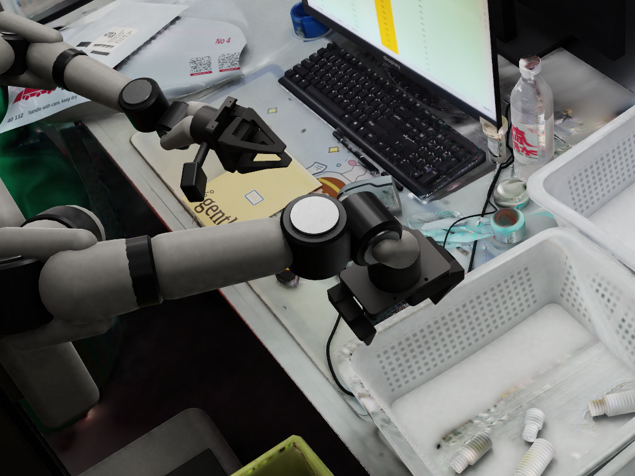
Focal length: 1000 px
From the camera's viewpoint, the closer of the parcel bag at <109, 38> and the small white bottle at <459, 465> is the small white bottle.
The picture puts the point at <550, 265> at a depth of 1.39 meters.
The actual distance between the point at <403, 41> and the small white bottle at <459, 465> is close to 0.74 meters.
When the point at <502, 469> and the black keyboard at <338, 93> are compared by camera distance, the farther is the black keyboard at <338, 93>.
